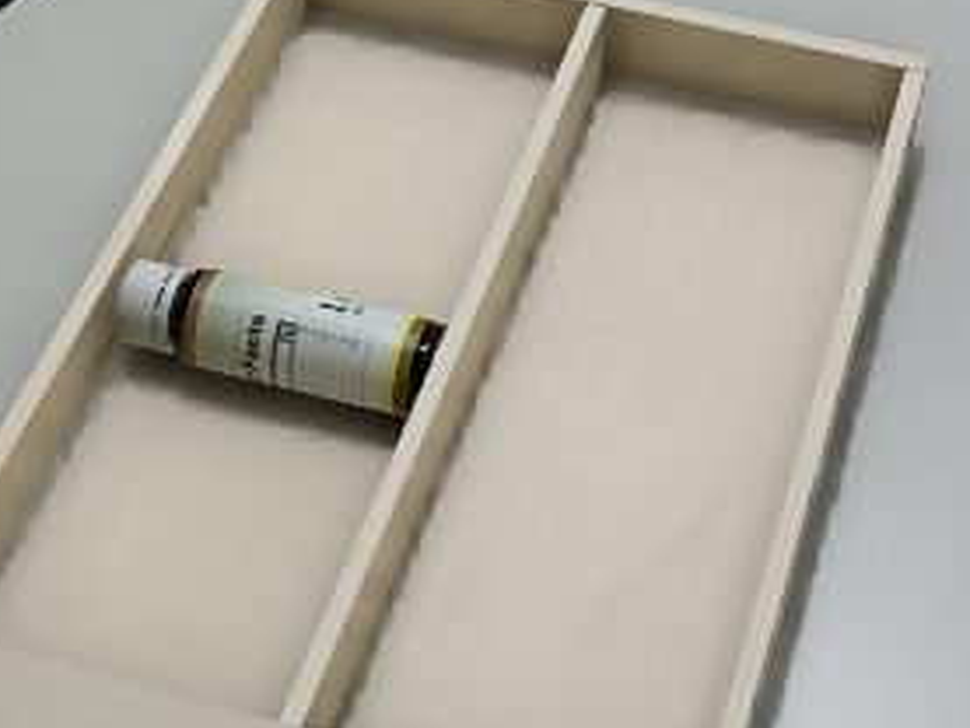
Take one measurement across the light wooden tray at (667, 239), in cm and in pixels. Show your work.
Physical size ≈ 17.8 cm
Edges: (39, 360), (797, 566)
Apparent size = sqrt((797 - 39)^2 + (566 - 360)^2) = 785 px
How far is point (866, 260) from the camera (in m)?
0.567
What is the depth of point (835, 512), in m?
0.550
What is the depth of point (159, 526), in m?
0.539
